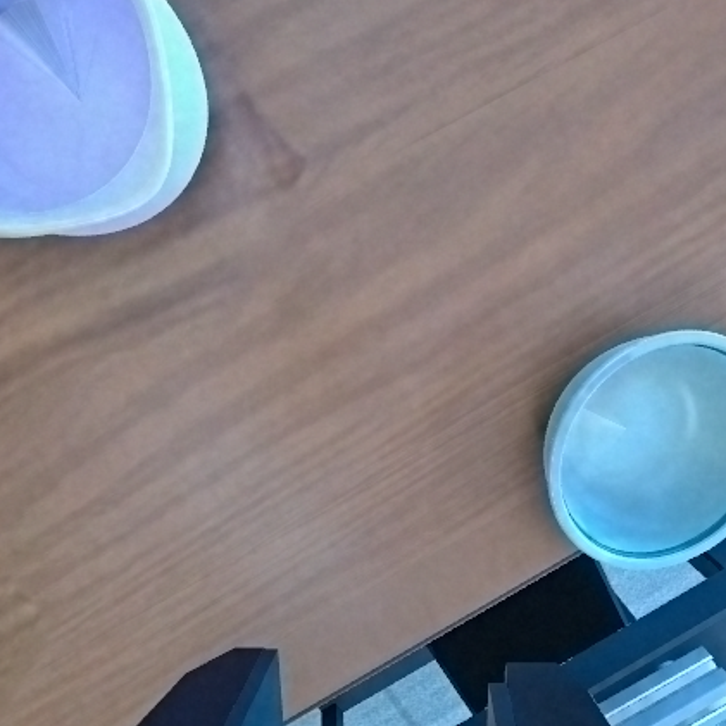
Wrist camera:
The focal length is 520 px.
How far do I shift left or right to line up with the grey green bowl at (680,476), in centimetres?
Right: 8.9 centimetres
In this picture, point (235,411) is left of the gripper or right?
Left
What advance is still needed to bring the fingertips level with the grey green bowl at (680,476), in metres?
Approx. 0.088 metres
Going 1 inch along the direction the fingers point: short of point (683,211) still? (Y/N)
Y
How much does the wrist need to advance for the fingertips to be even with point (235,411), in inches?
Approx. 2.6 inches
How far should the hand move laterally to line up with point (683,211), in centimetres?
Right: 8.2 centimetres
